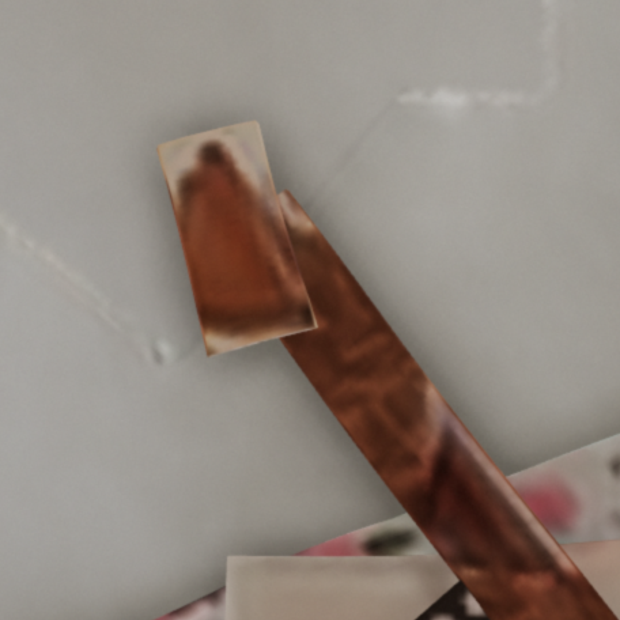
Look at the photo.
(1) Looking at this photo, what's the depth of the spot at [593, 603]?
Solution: 12.1 cm
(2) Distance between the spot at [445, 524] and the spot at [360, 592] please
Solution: 1.3 cm
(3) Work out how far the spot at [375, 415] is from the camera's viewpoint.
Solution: 12.5 cm
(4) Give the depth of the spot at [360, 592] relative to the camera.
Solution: 12.5 cm
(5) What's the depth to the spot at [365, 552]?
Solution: 13.0 cm
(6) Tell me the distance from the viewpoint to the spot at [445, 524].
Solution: 12.3 cm
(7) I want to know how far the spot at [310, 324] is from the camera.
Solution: 12.3 cm
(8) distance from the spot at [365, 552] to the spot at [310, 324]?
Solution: 3.0 cm
